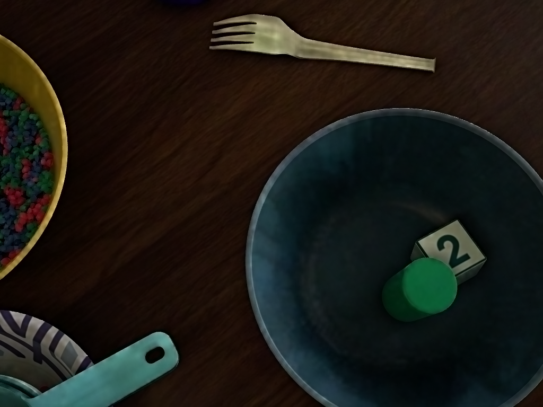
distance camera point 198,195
41.7 centimeters

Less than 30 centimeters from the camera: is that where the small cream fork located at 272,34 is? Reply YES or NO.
NO

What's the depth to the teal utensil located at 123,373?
33.0 centimeters

